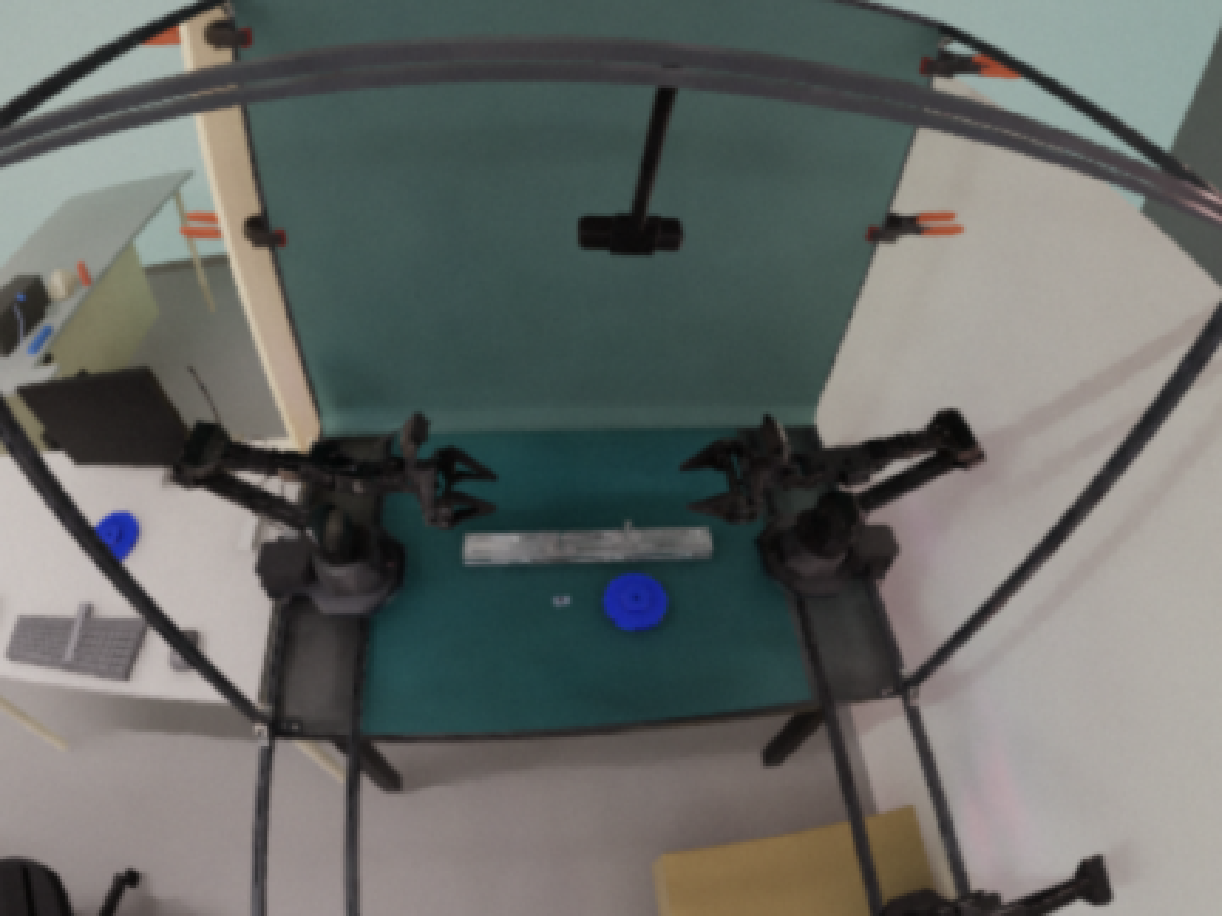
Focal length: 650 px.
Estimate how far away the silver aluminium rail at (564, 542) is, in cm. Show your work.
Actual span ≈ 49.8 cm
Endpoints: (465, 547), (711, 537)
Span in the image = √((711 − 465)² + (547 − 537)²) = 246 px
Depth = focal length × actual span / span in the image = 650 × 49.8 / 246 = 131.6 cm
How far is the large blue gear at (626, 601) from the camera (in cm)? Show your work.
Actual span ≈ 11.9 cm
Endpoints: (603, 601), (665, 601)
Span in the image = 665 − 603 = 62 px
Depth = focal length × actual span / span in the image = 650 × 11.9 / 62 = 124.8 cm
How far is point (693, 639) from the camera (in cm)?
121.0
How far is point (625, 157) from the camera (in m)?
1.04
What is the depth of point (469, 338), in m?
1.29
